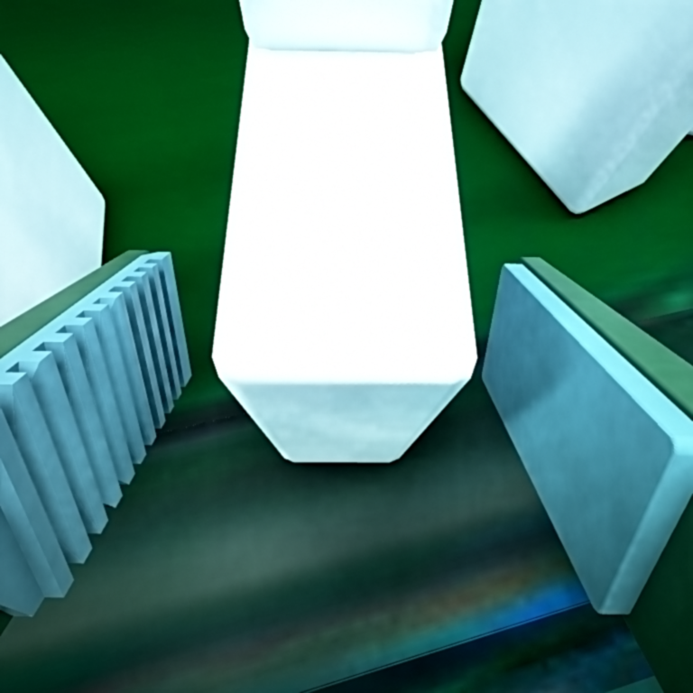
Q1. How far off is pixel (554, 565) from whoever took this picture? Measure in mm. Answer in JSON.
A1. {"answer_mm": 90}

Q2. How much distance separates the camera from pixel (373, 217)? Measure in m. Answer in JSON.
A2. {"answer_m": 0.05}

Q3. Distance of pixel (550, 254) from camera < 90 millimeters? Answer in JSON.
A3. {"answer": false}

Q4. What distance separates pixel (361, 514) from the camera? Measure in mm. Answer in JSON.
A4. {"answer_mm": 92}

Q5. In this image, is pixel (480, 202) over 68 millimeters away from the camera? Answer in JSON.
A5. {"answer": true}

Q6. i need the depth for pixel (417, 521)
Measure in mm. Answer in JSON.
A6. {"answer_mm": 92}

